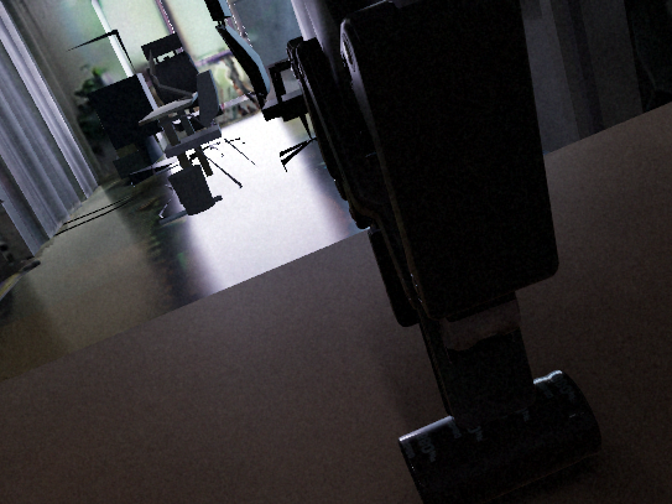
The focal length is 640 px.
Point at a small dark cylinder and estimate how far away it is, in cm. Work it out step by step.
Pixel: (546, 426)
Endpoints: (414, 482), (590, 405)
Apparent size = sqrt((590 - 414)^2 + (482 - 405)^2) = 192 px
Real size ≈ 6.1 cm
Distance = focal length * real size / apparent size = 640 * 6.1 / 192 = 20.3 cm
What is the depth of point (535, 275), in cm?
12.4
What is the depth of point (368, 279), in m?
0.429
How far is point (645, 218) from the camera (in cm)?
36.3
